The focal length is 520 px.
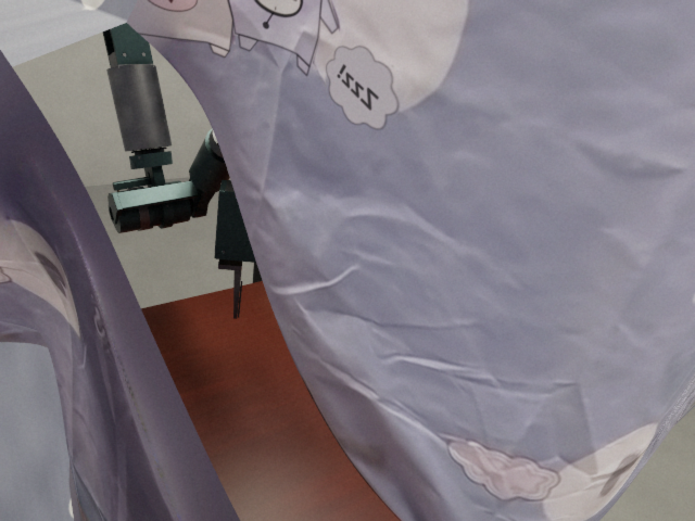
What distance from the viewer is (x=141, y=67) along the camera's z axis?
71.2 centimetres

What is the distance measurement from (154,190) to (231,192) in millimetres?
226

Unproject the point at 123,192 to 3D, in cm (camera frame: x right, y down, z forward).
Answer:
(-31.0, -9.4, 71.4)

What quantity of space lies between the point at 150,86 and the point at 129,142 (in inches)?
3.30

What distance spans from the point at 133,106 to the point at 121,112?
2.1cm

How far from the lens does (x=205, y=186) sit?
0.712 meters

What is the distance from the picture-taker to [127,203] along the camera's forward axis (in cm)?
71.3

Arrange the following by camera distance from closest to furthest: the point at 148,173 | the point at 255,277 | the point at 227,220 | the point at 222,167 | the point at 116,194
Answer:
the point at 227,220, the point at 222,167, the point at 116,194, the point at 148,173, the point at 255,277

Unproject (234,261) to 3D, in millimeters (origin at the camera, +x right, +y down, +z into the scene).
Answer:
(-136, 1, 619)

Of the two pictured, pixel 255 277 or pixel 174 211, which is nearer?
pixel 174 211

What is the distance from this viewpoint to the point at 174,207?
76.3cm

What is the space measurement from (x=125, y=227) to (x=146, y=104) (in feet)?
0.572

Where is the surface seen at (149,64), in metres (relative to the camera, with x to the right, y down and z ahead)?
(-0.276, -0.273, 0.721)

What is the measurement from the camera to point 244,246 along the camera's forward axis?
23.47 inches

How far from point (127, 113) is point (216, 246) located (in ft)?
0.905

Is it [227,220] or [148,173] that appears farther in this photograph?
[148,173]

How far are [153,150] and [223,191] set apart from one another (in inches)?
9.65

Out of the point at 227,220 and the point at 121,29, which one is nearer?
the point at 227,220

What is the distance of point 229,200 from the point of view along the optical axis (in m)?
0.570

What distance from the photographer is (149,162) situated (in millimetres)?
738

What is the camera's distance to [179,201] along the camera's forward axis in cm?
76.6

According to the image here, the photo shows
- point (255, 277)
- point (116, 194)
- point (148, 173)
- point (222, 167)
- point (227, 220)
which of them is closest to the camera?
point (227, 220)

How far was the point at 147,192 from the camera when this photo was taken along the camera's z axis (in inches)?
28.74
